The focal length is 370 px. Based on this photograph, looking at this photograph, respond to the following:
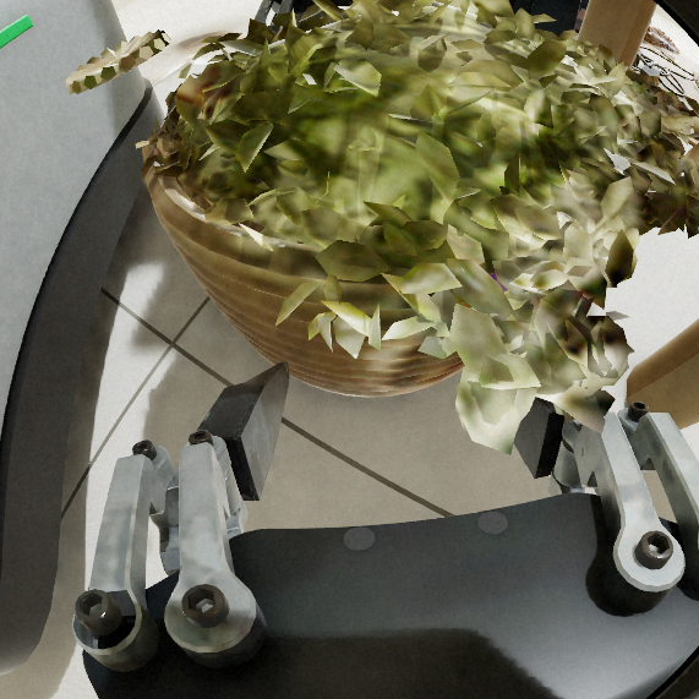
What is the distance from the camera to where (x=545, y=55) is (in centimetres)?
6.4

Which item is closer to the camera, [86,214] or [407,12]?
[407,12]

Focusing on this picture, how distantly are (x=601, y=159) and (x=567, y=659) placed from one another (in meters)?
0.109

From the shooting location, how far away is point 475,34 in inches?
3.01

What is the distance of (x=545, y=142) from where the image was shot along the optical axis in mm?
71

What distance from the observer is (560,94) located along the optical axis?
7.6 centimetres

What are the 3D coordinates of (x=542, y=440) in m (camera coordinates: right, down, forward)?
(0.047, 0.022, 0.079)

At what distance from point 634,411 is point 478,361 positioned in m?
0.045

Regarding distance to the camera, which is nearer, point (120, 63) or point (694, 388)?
point (120, 63)

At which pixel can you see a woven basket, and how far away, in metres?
(351,256), 0.067 metres

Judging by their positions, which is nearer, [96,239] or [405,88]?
[405,88]

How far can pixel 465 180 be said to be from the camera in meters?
0.073

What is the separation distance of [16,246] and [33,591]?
0.175m

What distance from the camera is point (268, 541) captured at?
1.90 inches

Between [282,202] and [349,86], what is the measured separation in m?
0.033

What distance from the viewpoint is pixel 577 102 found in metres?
0.074

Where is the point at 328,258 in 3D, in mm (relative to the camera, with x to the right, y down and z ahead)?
(-4, -17, 69)

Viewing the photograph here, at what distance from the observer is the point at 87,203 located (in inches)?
6.78
